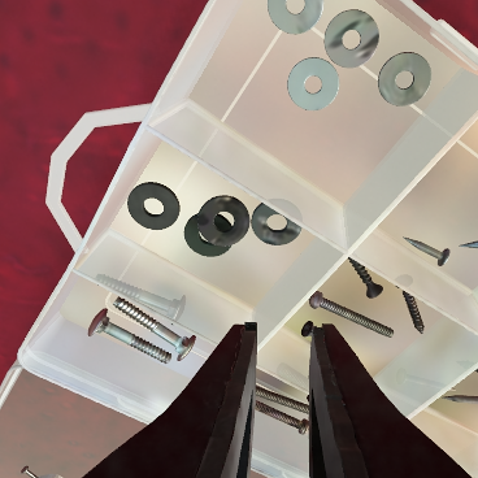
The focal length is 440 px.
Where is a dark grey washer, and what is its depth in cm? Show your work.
Location: (204, 226)
Edge pixels: (197, 220), (250, 220)
Size in pixels = 250 - 197 = 53 px
True size ≈ 1.7 cm
Depth = focal length · true size / size in pixels = 440 · 1.7 / 53 = 14.1 cm
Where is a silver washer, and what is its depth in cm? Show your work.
Location: (360, 22)
Edge pixels: (324, 38), (378, 38)
Size in pixels = 378 - 324 = 54 px
True size ≈ 1.4 cm
Depth = focal length · true size / size in pixels = 440 · 1.4 / 54 = 11.4 cm
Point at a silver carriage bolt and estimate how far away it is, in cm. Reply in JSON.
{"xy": [101, 322], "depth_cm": 15.4}
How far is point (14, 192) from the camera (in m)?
0.14
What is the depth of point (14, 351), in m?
0.18
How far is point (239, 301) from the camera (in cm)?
15.8
